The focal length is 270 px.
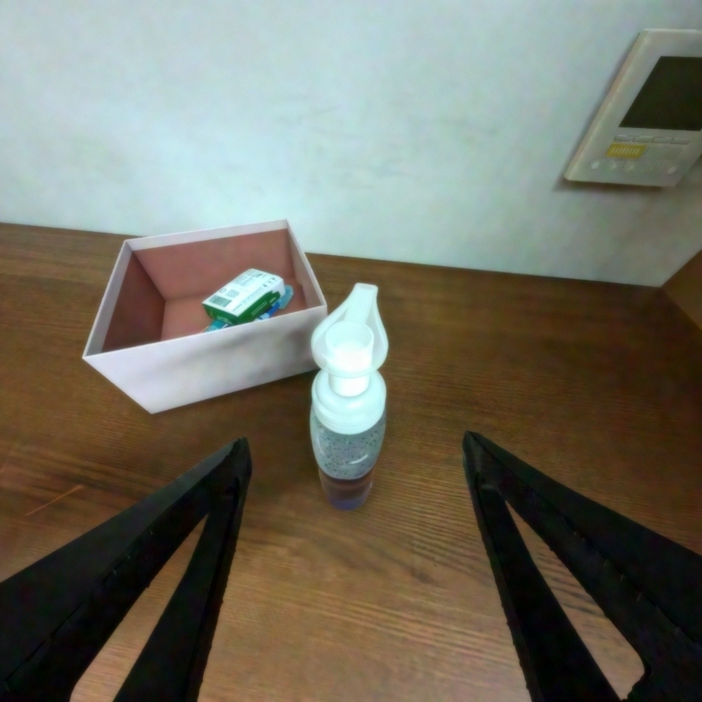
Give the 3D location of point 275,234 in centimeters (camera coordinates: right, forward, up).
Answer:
(-10.2, 37.1, 15.9)

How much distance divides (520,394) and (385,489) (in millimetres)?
183

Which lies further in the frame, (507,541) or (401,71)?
(401,71)

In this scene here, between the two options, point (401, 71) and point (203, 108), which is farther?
point (203, 108)

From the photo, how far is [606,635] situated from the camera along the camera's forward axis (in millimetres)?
178

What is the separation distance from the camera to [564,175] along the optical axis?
1.119ft

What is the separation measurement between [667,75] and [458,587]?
1.618ft

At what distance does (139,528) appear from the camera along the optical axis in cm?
4.7

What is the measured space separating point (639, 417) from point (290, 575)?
1.199 feet

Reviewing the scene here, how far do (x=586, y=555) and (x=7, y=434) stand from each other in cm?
42.7

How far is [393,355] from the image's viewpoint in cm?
33.1

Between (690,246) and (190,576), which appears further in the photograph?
(690,246)

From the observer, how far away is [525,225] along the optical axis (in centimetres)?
39.4

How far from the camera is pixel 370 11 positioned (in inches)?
10.62

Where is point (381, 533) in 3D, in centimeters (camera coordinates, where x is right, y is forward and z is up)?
(2.4, 21.3, -14.3)

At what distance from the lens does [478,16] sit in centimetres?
26.2

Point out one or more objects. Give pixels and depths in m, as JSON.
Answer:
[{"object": "pump bottle", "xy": [359, 454], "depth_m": 0.151}]

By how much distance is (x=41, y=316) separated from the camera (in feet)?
1.200
